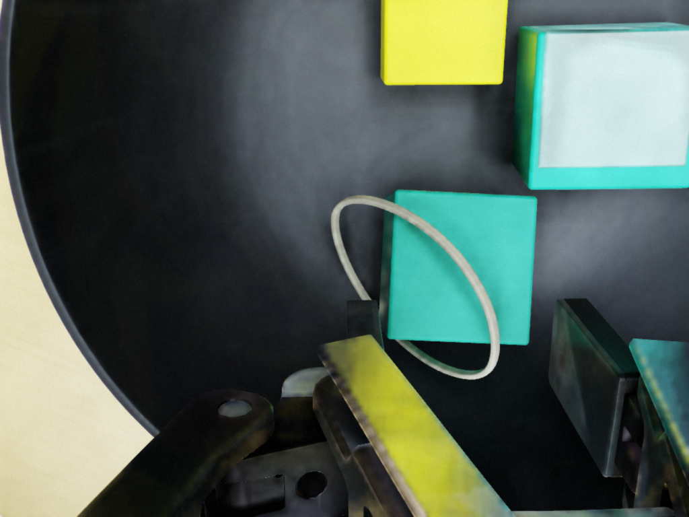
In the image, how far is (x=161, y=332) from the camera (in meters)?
0.15

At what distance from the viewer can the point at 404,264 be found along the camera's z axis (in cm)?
16.4

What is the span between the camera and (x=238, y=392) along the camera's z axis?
0.397 ft

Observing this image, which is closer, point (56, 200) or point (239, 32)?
point (56, 200)

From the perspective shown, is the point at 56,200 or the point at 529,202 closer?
the point at 56,200

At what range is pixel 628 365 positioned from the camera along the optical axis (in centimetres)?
13.4

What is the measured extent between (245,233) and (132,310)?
4.3 centimetres

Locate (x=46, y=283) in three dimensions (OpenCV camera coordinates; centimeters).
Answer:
(-5.2, 0.4, 13.0)

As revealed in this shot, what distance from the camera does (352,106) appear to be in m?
0.18

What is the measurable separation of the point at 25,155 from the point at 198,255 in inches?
2.15

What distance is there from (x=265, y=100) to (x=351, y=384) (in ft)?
0.31

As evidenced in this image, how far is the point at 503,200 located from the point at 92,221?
87 millimetres

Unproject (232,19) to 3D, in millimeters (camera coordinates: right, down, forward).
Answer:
(-26, -55, 170)

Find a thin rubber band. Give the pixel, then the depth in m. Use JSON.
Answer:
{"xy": [424, 359], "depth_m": 0.185}

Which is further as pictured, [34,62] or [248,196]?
[248,196]

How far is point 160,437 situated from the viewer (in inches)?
4.28

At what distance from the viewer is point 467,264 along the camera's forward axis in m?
0.16

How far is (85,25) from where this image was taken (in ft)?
0.45
